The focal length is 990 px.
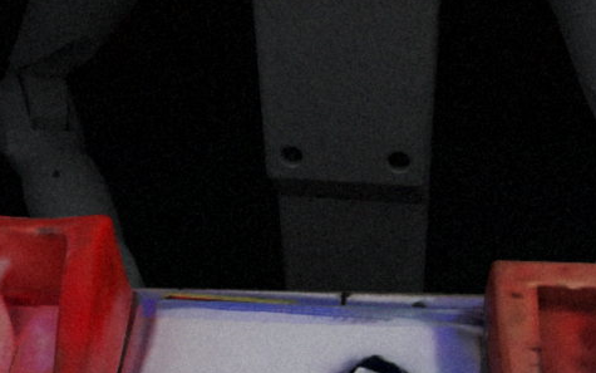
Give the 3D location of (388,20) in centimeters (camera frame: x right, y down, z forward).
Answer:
(9.0, -16.5, 99.9)

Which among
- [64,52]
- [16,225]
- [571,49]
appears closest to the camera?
[16,225]

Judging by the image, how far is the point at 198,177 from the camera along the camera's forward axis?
300.9cm

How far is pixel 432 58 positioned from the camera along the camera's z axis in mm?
1025

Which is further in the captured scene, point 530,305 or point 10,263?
point 10,263

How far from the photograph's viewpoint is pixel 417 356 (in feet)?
2.17

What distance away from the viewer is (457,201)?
9.432ft

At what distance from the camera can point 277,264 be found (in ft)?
8.87

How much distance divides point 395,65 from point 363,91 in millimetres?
47

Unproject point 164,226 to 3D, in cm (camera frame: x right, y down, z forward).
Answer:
(-38.3, 11.6, 284.2)

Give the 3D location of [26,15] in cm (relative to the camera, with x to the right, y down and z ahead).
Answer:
(-34.4, -21.7, 124.3)

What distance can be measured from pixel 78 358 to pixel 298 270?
0.74 m

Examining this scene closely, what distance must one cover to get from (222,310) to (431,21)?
429 mm

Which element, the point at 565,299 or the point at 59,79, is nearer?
the point at 565,299

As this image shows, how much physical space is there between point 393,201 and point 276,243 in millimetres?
1564

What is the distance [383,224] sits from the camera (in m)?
1.25

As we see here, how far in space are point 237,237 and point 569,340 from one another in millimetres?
2171

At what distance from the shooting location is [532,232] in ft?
9.06

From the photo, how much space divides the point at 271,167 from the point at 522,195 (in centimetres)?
186.7

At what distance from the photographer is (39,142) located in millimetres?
1275

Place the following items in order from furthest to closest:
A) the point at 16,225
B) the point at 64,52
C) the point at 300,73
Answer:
1. the point at 64,52
2. the point at 300,73
3. the point at 16,225

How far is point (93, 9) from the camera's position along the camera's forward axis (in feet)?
3.85

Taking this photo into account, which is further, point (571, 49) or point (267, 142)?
point (267, 142)
